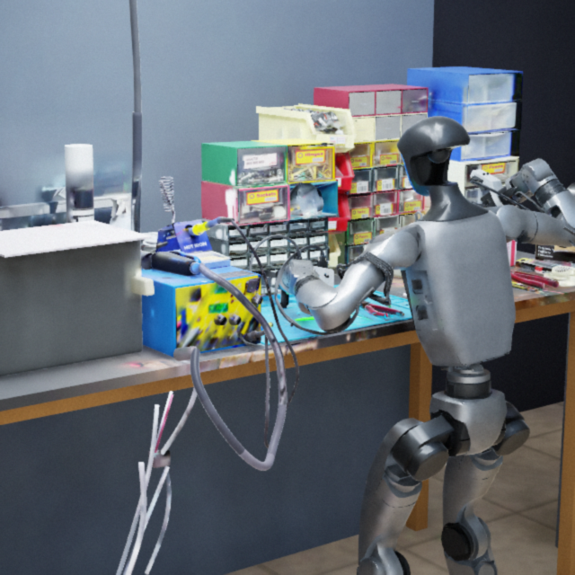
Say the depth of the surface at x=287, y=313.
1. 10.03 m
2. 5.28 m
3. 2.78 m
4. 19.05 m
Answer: 3. 2.78 m
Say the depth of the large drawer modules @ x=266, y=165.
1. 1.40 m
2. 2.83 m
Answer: 2. 2.83 m
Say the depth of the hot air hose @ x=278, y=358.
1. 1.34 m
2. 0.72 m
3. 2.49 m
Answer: 3. 2.49 m
